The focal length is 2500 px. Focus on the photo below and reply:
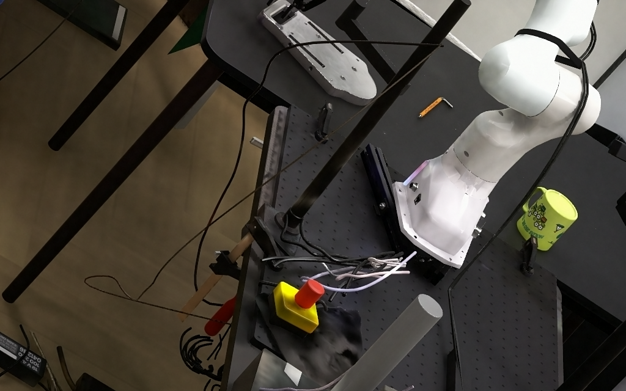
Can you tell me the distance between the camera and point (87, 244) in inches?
218.61

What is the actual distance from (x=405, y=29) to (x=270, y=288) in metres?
1.319

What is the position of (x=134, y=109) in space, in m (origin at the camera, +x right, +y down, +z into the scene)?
(-0.436, -0.211, 6.109)

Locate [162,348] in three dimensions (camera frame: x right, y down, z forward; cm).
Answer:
(-32.7, 33.4, 544.6)

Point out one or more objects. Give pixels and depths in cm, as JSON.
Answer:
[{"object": "green mug", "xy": [548, 226], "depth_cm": 508.1}, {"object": "stop switch", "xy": [298, 313], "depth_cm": 419.1}]

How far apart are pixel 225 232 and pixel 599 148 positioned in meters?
0.924

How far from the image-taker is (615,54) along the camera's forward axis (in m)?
6.167

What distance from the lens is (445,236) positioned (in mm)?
4627

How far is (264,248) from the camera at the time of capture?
4367 mm

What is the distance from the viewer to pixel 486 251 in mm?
4891

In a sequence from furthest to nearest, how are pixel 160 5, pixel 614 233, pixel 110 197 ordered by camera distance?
pixel 160 5
pixel 110 197
pixel 614 233

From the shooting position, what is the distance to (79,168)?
226.78 inches

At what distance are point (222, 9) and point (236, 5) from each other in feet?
0.203

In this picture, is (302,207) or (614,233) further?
(614,233)

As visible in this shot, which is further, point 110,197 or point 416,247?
point 110,197

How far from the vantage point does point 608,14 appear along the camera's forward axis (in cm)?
617.6

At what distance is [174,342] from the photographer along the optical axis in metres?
5.490

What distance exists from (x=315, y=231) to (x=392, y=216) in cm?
21.1
